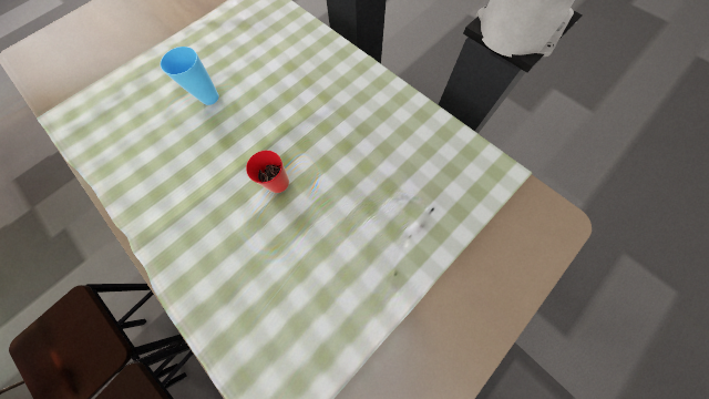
point <362, 355> depth (from camera)	42.2 cm.
point <559, 235> distance to camera	47.6 cm.
farther from viewpoint the red cup seen at <276, 183> vs the blue cup seen at <183, 70>	The blue cup.
further back: the stool seen at <79, 323> or point <178, 143>	The stool seen at <79, 323>.
